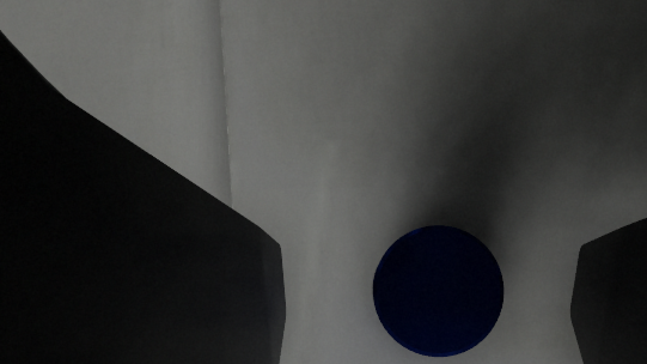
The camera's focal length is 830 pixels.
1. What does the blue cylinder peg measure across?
1.6 cm, roughly.
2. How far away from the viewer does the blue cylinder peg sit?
Looks like 10.0 cm.
